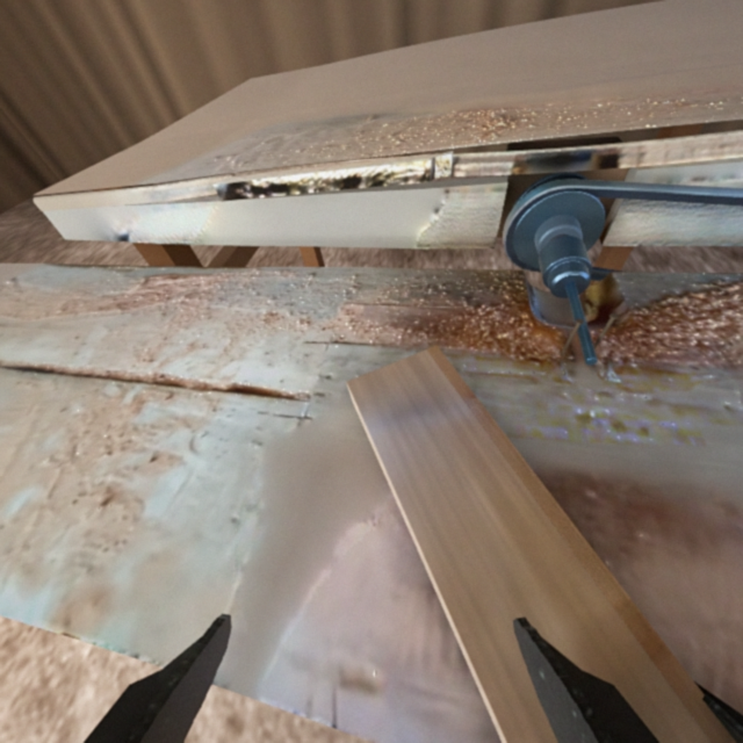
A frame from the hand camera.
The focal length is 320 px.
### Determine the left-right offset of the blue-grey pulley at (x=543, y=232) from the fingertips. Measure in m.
Just about 0.185 metres right.

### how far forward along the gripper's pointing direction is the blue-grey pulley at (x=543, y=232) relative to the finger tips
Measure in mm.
It's 202 millimetres.

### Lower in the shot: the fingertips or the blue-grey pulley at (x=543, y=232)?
The fingertips are lower in the shot.

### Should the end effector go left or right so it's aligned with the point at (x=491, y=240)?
That's right.

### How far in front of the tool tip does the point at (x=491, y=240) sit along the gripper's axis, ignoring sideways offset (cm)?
28.1 centimetres in the pointing direction.

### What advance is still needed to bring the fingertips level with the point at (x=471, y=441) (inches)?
2.9 inches in the pointing direction.

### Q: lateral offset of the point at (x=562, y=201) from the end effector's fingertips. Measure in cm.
Close to 19.9 centimetres right.

